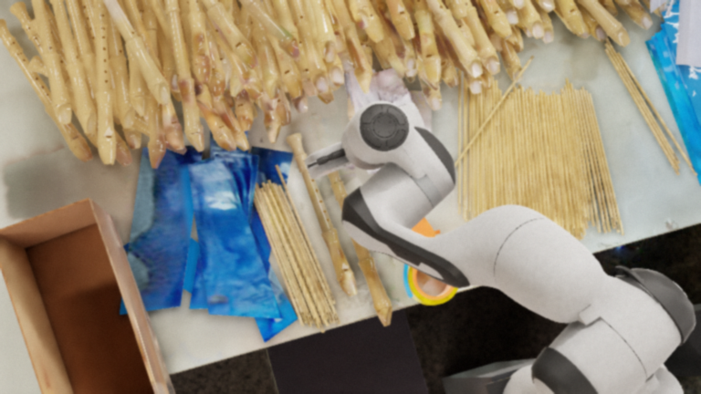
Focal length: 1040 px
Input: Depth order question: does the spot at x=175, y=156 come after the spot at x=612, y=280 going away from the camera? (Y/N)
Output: Y
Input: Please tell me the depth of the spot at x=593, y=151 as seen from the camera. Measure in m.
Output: Roughly 2.0 meters
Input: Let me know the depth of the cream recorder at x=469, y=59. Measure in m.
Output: Roughly 1.8 meters
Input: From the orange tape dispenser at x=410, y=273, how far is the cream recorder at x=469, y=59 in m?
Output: Roughly 0.4 meters
